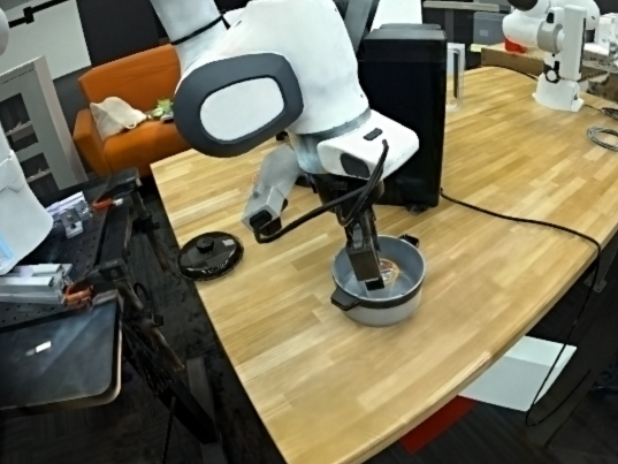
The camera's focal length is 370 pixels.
**At what distance from the camera does the black pot lid at x=214, y=256 appear? Use a full sentence.**
The camera sees the black pot lid at x=214, y=256 at a depth of 606 mm.

**Is the camera more than 900 mm away from pixel x=152, y=269?**
yes

**distance from camera to pixel x=231, y=350? Use a full sentence.**
The depth of pixel x=231, y=350 is 476 mm.

**Calculate the distance from pixel x=92, y=333 to the black pot lid at x=214, y=256. Use a full sentence.**
Pixel x=92, y=333 and the black pot lid at x=214, y=256 sit about 242 mm from each other.

